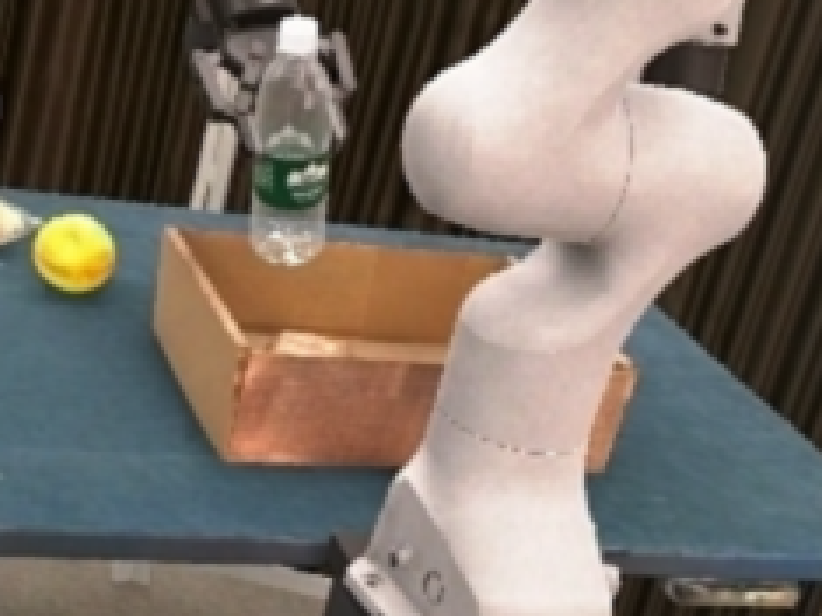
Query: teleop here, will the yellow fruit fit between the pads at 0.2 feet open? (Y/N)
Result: N.
